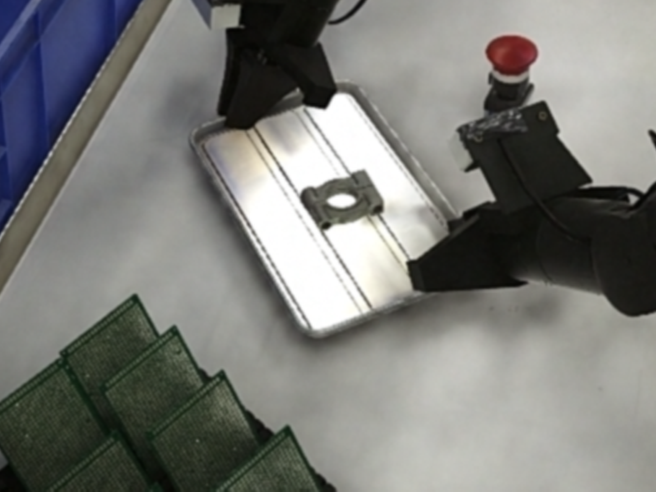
How wide must the gripper open to fit around the grey metal clamp block at (359, 190)? 52 millimetres.
Estimate the distance between the camera and the grey metal clamp block at (359, 190). 1008 millimetres.
